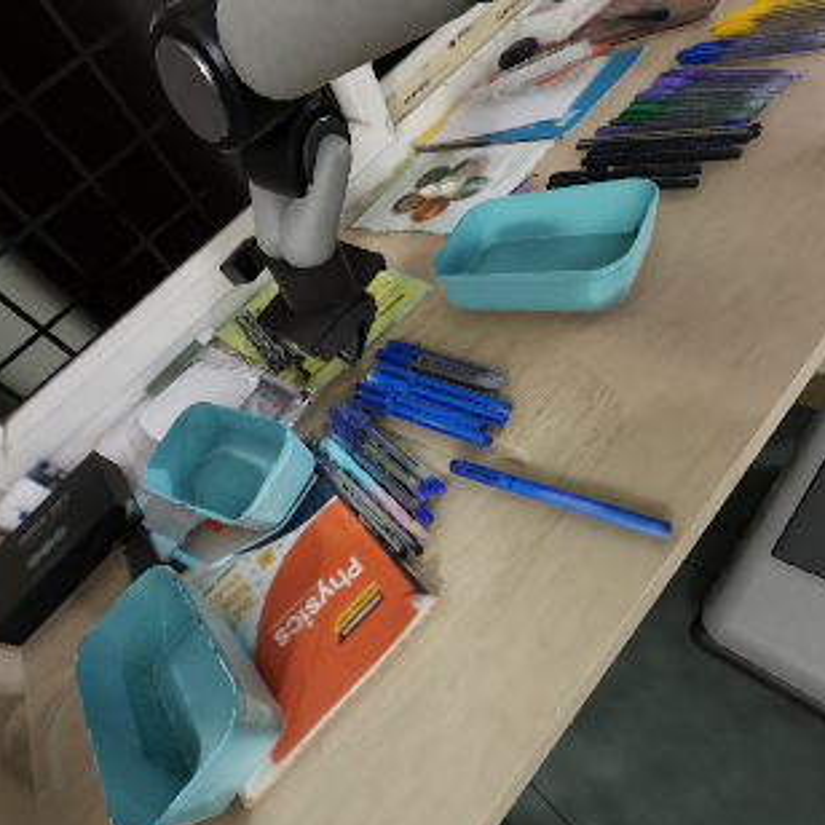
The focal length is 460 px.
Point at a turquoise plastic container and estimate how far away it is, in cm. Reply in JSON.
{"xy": [534, 255], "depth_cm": 45.7}
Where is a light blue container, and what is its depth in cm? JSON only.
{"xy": [202, 695], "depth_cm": 32.7}
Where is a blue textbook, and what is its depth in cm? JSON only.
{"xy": [566, 124], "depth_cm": 57.8}
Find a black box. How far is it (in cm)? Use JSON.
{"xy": [87, 494], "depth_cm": 49.5}
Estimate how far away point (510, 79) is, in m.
0.72
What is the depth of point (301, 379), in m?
0.52
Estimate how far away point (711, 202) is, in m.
0.40
